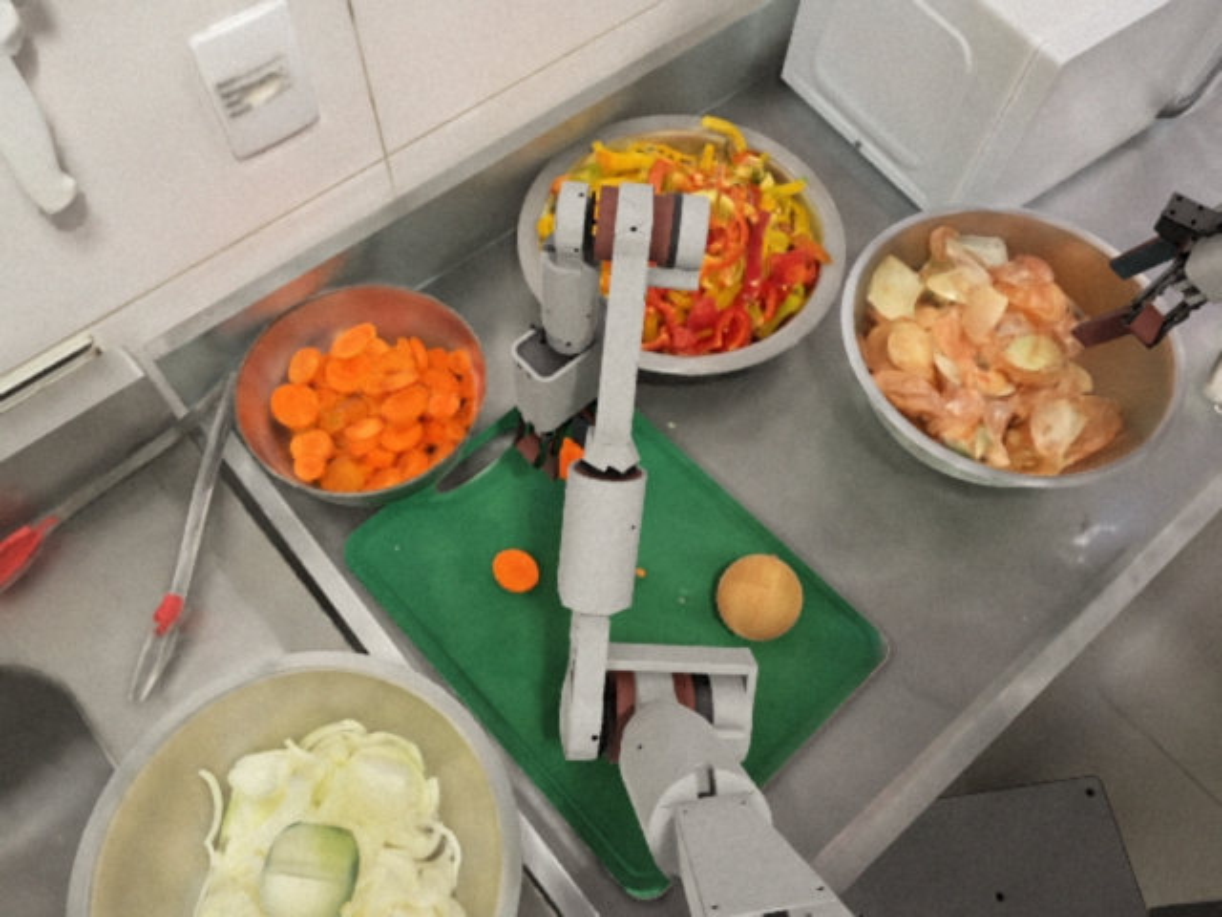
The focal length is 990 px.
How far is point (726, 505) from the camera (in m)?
0.949
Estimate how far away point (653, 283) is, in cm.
62.0
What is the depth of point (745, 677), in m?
0.709
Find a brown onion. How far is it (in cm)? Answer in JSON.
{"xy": [749, 595], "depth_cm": 83.7}
